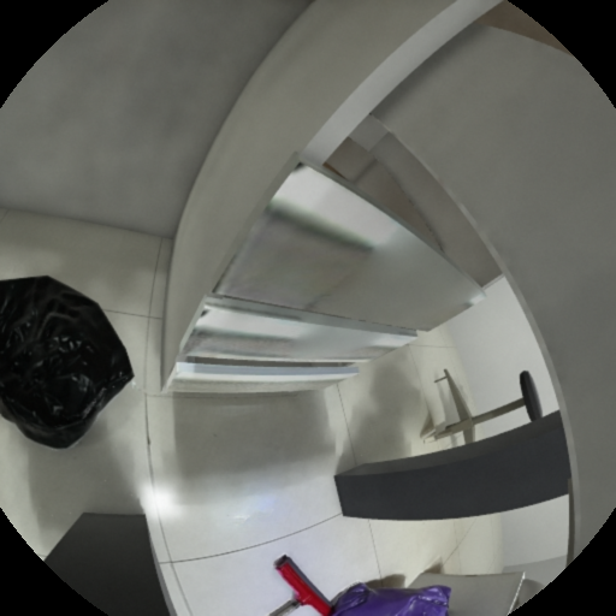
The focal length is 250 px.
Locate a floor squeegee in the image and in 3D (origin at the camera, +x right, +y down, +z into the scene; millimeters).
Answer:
(300, 587), at (-20, 698, 349)

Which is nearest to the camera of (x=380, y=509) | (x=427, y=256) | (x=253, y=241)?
(x=253, y=241)

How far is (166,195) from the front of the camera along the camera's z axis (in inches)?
22.35

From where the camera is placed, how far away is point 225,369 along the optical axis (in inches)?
13.97

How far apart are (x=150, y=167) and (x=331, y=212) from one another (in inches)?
23.76

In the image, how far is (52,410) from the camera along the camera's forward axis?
9.96 inches

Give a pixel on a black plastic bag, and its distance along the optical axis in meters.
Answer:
[83,351], 0.311 meters

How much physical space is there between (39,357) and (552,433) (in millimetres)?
931

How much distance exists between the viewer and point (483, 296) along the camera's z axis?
0.33 m

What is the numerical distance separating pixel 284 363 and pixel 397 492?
1.387 ft

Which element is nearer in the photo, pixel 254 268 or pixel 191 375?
pixel 254 268

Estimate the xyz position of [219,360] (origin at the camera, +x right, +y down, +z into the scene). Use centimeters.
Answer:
(-17.5, 10.4, 47.2)

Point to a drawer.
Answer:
(326,252)

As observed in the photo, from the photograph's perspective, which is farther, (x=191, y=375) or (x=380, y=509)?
(x=380, y=509)

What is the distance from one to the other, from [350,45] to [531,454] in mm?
589

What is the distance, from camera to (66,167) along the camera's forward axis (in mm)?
363

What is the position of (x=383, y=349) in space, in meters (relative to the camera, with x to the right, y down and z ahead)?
(0.139, 0.076, 0.448)

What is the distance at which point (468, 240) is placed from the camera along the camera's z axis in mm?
357

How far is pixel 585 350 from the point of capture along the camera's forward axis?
35 mm

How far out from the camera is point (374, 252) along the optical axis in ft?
0.62
